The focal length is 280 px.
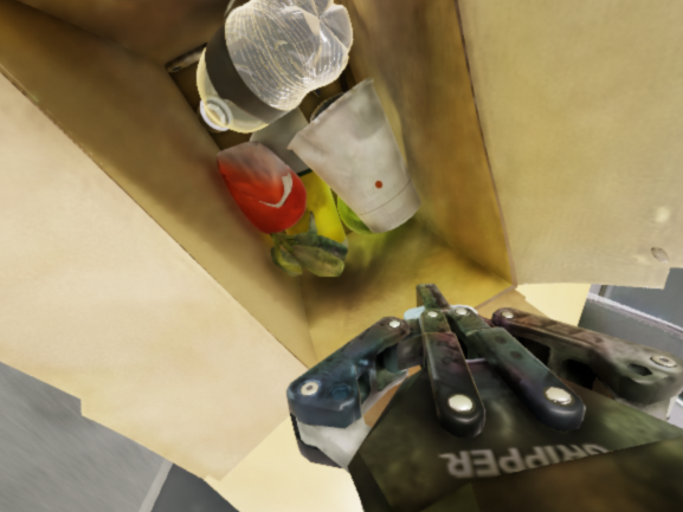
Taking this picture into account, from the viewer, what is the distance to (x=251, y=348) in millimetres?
168

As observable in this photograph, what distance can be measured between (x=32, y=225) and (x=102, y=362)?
64mm

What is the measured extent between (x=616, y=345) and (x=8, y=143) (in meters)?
0.223

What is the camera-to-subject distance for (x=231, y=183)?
24.3 cm

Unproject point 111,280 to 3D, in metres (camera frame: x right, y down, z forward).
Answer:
(-0.100, 0.014, 0.137)

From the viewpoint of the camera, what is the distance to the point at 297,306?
0.877ft

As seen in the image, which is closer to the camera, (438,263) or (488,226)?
(488,226)

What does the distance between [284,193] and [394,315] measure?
14.0 cm

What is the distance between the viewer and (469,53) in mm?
134

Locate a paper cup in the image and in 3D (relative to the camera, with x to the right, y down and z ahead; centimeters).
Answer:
[380,194], at (3.8, -4.9, 25.1)

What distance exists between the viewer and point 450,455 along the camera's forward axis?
58mm

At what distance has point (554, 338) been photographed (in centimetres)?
9.4

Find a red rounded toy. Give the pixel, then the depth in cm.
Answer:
(262, 205), 24.8 cm

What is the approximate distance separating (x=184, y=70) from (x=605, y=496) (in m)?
0.383

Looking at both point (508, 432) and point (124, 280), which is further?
point (124, 280)

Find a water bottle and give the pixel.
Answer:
[258, 79]

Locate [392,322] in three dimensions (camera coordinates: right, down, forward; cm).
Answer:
(2.3, 3.0, 11.7)

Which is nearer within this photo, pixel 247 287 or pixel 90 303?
pixel 90 303

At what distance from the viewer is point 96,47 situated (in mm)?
190

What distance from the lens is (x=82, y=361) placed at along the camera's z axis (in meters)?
0.137
